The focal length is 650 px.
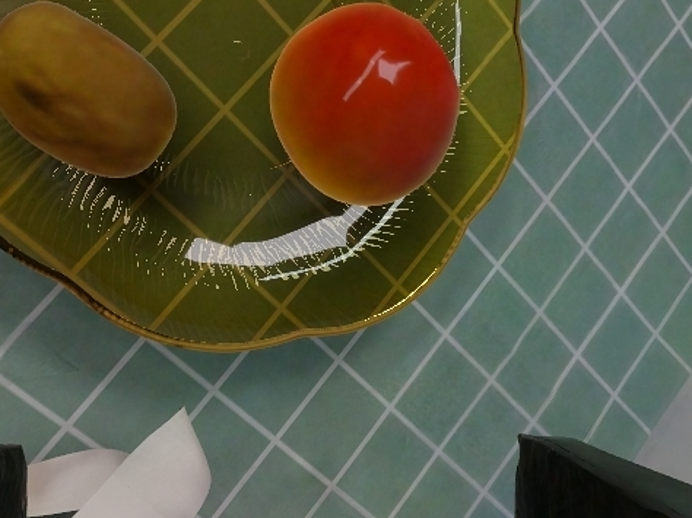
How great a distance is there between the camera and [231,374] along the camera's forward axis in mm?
285

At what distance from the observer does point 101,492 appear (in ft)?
0.55

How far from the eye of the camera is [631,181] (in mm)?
381

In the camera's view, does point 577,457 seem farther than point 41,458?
No

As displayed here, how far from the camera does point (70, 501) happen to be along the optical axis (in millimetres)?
227

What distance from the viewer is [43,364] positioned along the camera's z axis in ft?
0.83

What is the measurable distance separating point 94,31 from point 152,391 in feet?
0.47

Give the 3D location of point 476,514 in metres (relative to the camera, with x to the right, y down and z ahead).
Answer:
(0.070, 0.137, 0.347)

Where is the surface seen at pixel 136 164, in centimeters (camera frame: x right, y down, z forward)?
(-7.4, -3.3, 22.6)

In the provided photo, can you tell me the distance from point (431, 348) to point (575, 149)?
138 millimetres

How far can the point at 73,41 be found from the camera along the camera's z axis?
20.4 centimetres

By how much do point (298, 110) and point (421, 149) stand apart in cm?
4.6

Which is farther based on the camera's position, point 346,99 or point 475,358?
point 475,358

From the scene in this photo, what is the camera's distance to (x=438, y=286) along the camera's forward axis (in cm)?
32.9

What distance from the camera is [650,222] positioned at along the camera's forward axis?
1.275 ft

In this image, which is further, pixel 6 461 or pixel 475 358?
pixel 475 358

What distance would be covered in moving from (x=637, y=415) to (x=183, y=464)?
0.986 feet
